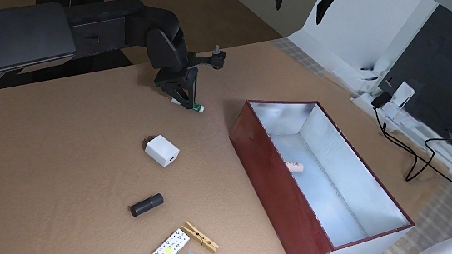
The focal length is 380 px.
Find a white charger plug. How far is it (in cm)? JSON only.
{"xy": [164, 151], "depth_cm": 66.5}
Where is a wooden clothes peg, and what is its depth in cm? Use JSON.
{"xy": [193, 231], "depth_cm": 59.1}
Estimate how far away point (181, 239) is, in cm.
56.7
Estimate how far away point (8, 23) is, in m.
0.535
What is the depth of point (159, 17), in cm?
69.3
